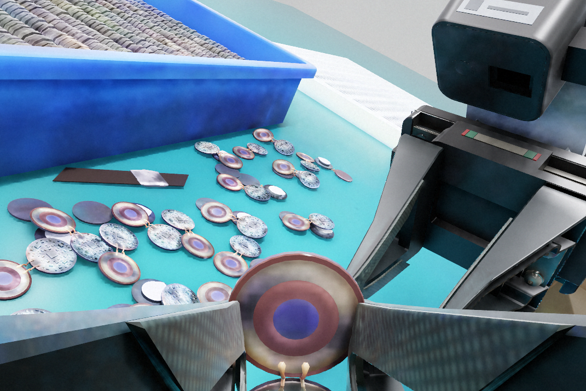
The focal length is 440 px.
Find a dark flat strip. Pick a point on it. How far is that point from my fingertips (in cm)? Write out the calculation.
Where the fingertips would meet: pixel (292, 331), depth ≈ 8.6 cm
Dark flat strip: pixel (69, 173), depth ≈ 30.7 cm
Ahead = object depth - fingertip depth = 30.7 - 8.6 = 22.1 cm
Right of the fingertips ≈ -14.4 cm
Down from the fingertips ≈ -7.5 cm
Total distance = sqrt(ahead^2 + right^2 + down^2) = sqrt(22.1^2 + (-14.4)^2 + (-7.5)^2) = 27.4 cm
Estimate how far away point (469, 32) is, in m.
0.15
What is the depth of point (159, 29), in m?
0.52
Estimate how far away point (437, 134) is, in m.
0.21
